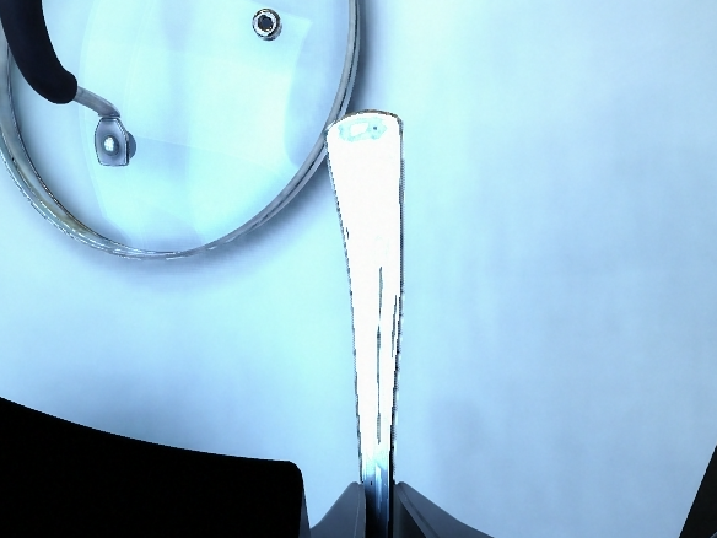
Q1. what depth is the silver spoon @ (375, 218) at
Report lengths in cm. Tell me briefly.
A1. The silver spoon @ (375, 218) is at a depth of 11.7 cm.

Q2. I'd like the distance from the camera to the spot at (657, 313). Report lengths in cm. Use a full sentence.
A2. In camera coordinates, the spot at (657, 313) has a depth of 17.5 cm.

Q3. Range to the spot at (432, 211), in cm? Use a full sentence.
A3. In camera coordinates, the spot at (432, 211) has a depth of 19.4 cm.

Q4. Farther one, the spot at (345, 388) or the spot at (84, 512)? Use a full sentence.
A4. When the spot at (345, 388) and the spot at (84, 512) are compared by camera distance, the farther is the spot at (345, 388).

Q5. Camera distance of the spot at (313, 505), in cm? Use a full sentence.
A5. As far as I can tell, the spot at (313, 505) is 21.2 cm from the camera.

